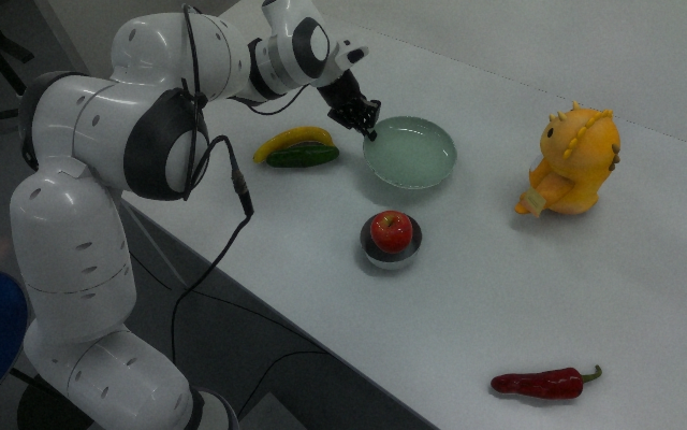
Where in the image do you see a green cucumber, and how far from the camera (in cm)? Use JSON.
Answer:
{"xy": [279, 158], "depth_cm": 116.1}

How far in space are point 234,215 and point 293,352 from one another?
760 millimetres

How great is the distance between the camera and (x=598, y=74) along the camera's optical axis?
1.251 meters

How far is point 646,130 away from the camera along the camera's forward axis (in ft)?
3.692

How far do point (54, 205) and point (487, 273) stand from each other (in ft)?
2.393

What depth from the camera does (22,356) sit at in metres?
1.836

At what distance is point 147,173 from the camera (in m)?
0.512

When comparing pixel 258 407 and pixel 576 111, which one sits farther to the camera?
pixel 258 407

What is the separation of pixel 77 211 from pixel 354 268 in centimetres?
58.1

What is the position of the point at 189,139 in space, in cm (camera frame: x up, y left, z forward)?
(7.8, 15.9, 53.2)

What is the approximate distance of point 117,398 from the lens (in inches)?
24.43

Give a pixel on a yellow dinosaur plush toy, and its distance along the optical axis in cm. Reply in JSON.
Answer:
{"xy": [581, 155], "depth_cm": 86.0}

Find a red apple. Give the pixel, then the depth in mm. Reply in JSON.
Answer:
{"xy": [399, 227], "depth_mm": 959}

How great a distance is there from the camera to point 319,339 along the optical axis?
0.927 metres

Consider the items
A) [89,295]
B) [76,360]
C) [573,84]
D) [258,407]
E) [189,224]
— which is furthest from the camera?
[258,407]

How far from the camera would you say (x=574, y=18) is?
139.3 centimetres

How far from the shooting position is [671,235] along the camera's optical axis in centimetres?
96.7

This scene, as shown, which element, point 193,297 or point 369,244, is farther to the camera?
point 193,297

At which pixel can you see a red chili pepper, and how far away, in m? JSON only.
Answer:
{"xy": [560, 388], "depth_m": 0.793}

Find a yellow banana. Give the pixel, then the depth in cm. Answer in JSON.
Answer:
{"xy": [303, 135], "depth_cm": 120.6}

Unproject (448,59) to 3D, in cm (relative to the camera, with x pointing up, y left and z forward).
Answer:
(40.4, -27.3, 134.7)

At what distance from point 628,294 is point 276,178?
29.02 inches

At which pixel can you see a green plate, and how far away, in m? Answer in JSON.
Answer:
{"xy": [408, 143], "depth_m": 1.127}
